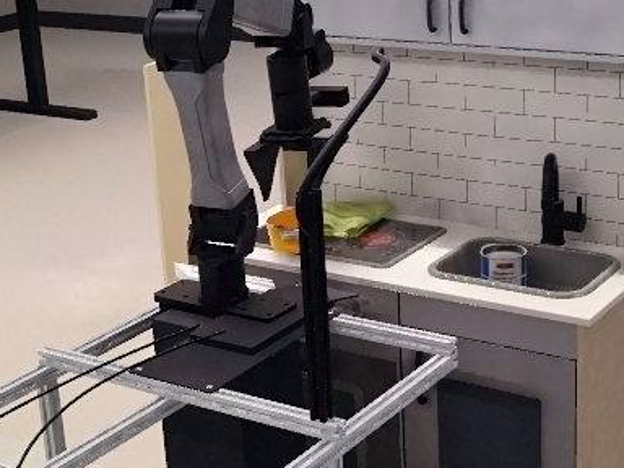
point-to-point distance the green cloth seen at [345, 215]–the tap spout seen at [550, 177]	0.39 m
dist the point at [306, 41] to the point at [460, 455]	0.62 m
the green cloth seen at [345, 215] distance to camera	2.12 m
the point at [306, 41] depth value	1.85 m
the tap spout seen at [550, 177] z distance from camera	1.85 m
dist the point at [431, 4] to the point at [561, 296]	0.48 m
